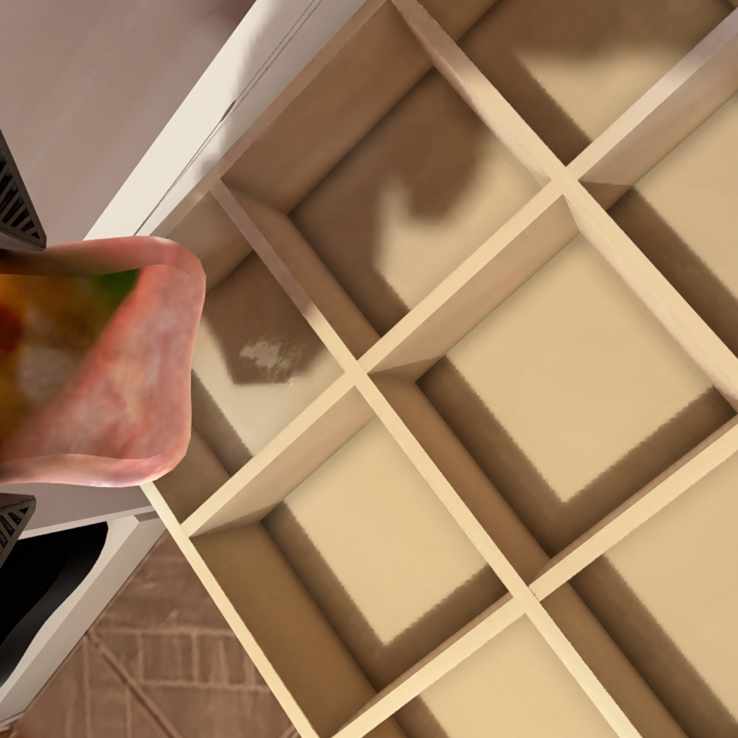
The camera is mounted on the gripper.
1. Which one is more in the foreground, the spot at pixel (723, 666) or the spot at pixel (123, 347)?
The spot at pixel (123, 347)
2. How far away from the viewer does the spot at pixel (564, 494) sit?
10.0 in
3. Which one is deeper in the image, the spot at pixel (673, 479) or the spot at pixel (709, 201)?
The spot at pixel (709, 201)
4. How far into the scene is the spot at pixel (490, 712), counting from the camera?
10.2 in
